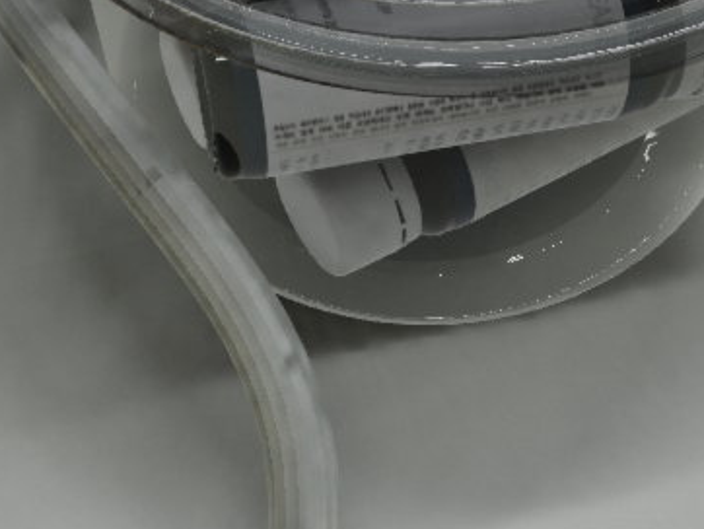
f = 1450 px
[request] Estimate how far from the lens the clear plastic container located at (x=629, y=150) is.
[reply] 0.19m.
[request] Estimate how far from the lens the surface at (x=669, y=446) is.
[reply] 0.22m.
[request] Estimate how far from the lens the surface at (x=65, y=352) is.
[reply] 0.22m.
